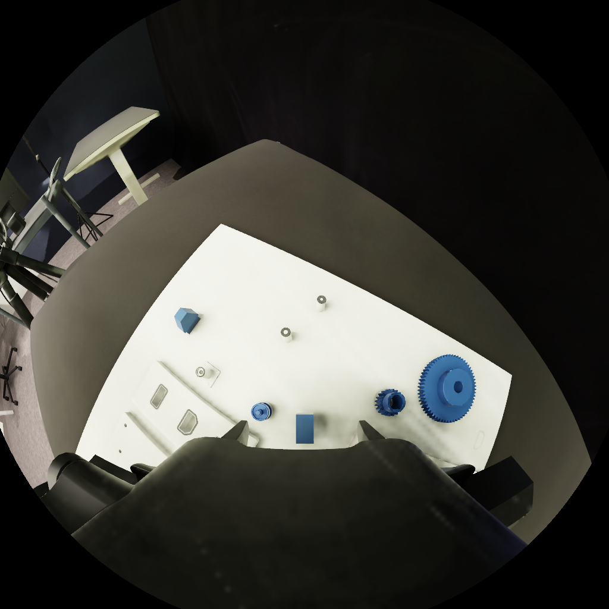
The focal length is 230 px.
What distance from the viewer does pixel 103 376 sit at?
0.174m

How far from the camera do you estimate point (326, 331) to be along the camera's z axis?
193mm

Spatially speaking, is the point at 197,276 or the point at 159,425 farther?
the point at 197,276

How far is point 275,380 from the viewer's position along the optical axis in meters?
0.176

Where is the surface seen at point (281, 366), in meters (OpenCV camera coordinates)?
(-0.019, 0.051, 0.181)

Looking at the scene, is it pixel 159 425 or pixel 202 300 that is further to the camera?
pixel 202 300

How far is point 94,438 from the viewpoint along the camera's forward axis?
0.139m

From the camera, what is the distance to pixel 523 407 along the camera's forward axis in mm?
157

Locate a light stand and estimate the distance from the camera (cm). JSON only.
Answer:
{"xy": [56, 271], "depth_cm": 26.3}

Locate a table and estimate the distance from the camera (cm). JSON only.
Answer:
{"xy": [112, 137], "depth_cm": 59.3}

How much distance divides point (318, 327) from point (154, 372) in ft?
0.510

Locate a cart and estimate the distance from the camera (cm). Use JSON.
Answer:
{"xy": [93, 226], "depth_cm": 83.4}

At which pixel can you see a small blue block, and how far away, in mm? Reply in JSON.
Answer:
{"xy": [185, 322], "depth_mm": 176}

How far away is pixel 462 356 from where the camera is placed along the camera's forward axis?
181mm

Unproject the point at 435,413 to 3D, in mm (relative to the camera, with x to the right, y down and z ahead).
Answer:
(110, 91, 152)

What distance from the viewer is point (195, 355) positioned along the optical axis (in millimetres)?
183

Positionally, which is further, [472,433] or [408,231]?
[408,231]

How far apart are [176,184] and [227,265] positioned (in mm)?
222

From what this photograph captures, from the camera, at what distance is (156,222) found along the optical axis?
262mm

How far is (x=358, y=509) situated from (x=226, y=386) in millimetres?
179

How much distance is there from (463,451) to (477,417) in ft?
0.117
